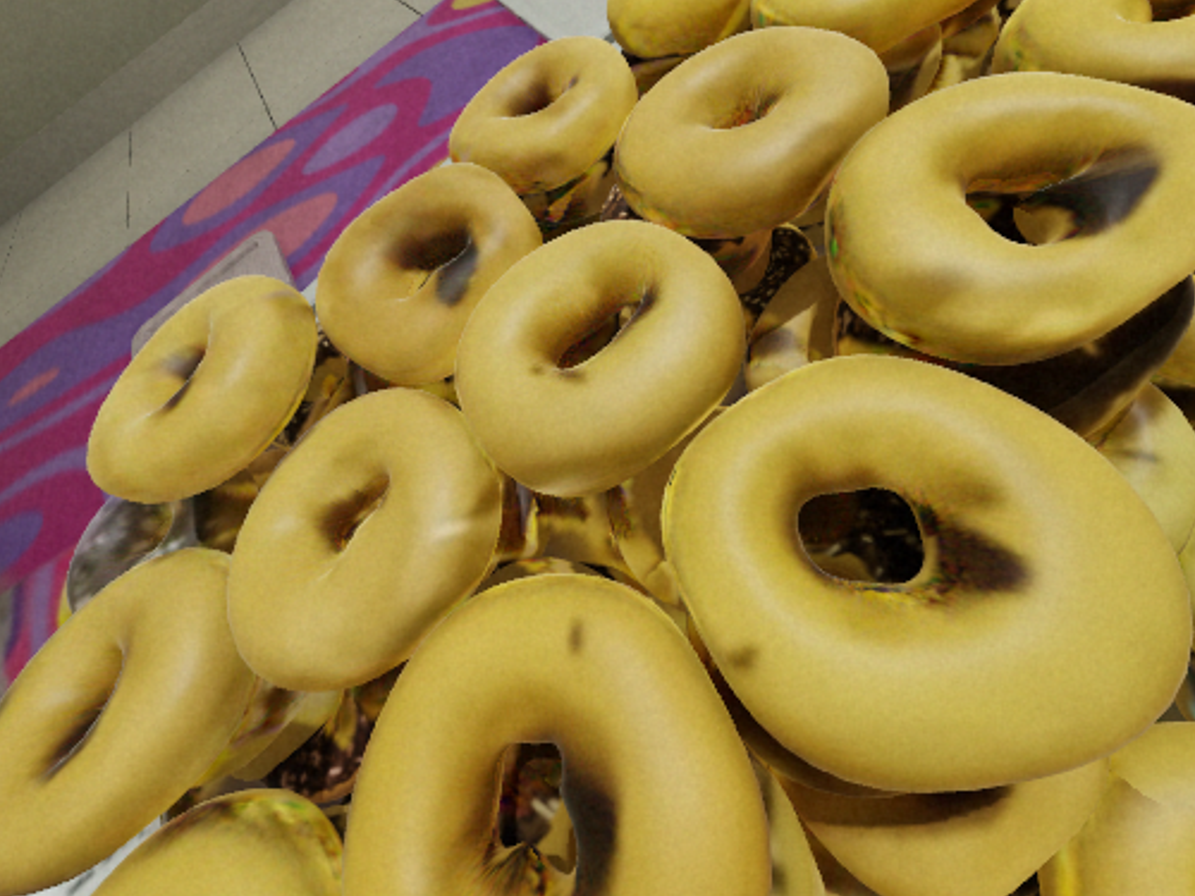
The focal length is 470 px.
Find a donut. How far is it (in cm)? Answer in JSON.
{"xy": [1055, 677], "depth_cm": 6.3}
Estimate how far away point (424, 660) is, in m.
0.095
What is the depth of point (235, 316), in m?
0.151
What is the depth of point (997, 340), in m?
0.091
